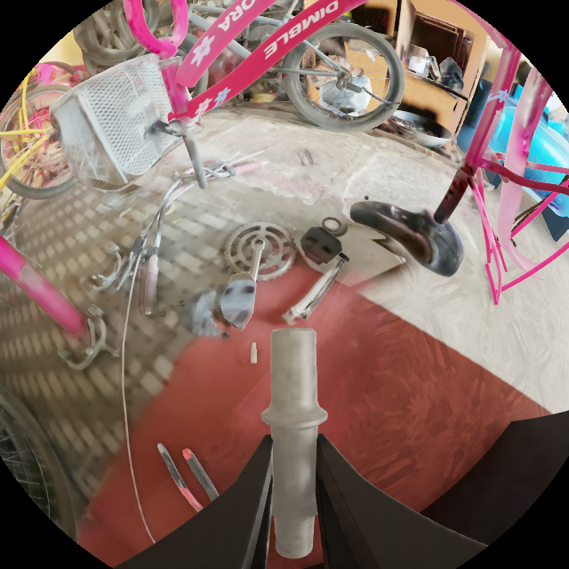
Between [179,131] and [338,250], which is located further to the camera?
[338,250]

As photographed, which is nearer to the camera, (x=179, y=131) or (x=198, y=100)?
(x=198, y=100)

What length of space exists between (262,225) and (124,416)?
44.9cm

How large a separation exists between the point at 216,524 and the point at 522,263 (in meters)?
0.688

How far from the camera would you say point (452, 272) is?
34.6 cm

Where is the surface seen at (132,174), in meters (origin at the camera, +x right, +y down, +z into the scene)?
(-0.241, -0.175, 0.279)

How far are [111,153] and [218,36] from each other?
0.723 ft

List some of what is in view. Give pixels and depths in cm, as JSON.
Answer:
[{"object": "yellow bicycle", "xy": [63, 187], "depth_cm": 57.5}, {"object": "brake caliper", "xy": [92, 355], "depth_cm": 31.3}, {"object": "grey crank axle", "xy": [296, 403], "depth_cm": 6.7}, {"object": "grey bicycle", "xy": [334, 30], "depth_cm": 43.3}, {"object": "bicycle crankset", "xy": [241, 298], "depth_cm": 32.7}]

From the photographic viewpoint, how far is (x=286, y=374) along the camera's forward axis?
0.229 feet

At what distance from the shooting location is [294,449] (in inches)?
2.43

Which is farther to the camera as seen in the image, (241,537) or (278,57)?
(278,57)

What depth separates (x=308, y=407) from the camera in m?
0.067

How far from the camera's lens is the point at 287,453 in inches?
2.43

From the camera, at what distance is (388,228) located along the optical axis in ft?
1.182

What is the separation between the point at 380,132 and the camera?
2.573ft

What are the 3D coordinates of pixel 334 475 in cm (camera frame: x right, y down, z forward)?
(1.3, 4.9, 4.3)

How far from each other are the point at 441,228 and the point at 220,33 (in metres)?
0.479

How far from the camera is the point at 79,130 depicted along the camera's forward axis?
0.190m
